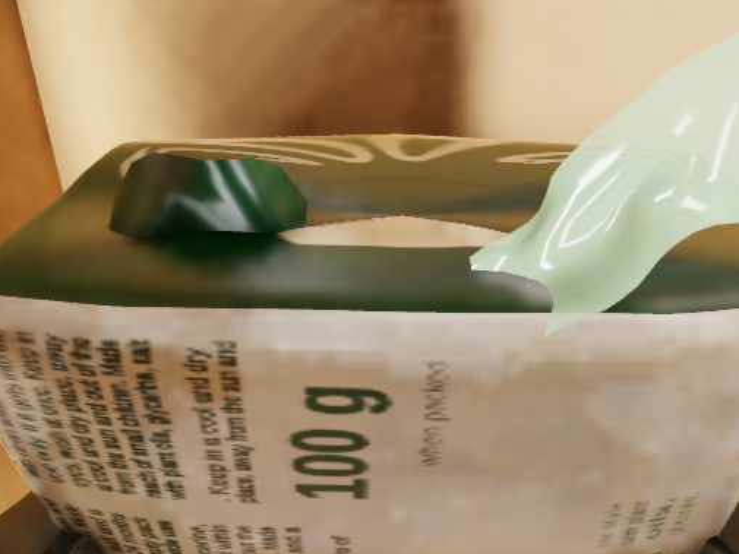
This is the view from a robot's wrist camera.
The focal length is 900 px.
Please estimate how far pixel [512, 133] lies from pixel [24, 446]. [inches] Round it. 3 in
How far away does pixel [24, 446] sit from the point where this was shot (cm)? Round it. 6 cm
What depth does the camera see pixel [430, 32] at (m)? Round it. 0.11 m
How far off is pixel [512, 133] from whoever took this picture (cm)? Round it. 11 cm
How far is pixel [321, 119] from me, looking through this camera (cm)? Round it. 12 cm
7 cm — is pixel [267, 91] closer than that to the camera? no
